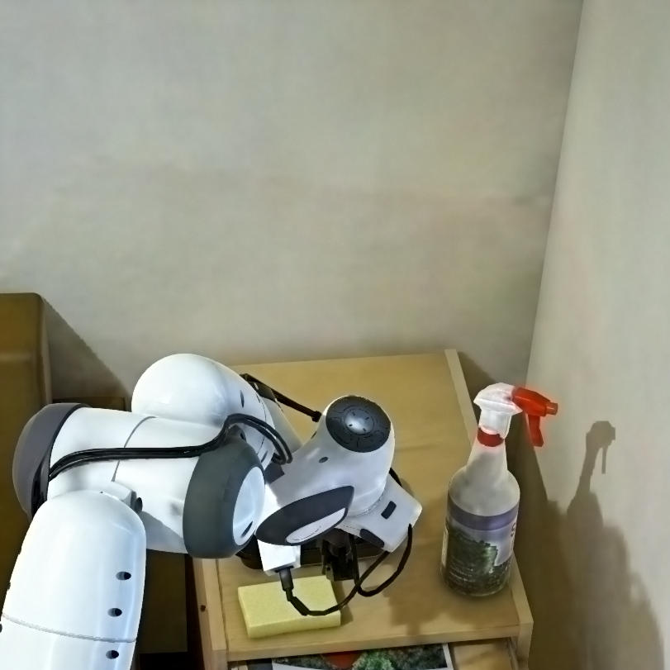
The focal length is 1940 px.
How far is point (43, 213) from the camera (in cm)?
251.0
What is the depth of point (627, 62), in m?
2.205
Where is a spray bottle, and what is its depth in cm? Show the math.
Position in the image: (463, 570)
Opposite edges: (446, 513), (517, 520)
Apparent size = √((517 - 446)² + (520 - 513)²) = 71 px
Physical size ≈ 8.6 cm
Depth = focal length · physical size / apparent size = 1940 · 8.6 / 71 = 235.0 cm
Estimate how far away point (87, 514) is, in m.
1.537
